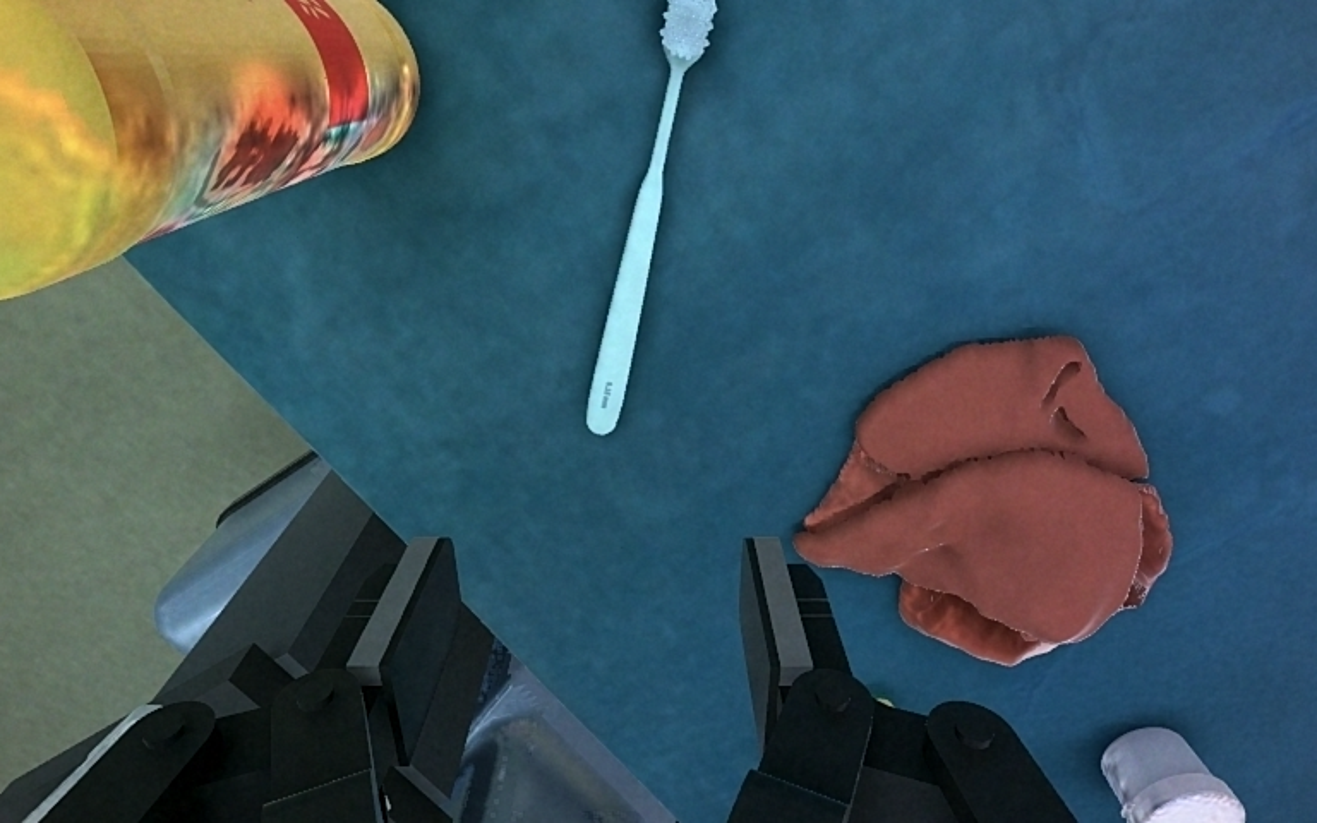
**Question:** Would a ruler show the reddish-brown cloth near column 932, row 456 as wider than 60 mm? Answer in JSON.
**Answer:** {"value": true}

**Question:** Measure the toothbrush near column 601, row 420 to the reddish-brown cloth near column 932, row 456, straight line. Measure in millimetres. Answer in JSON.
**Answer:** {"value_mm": 150}

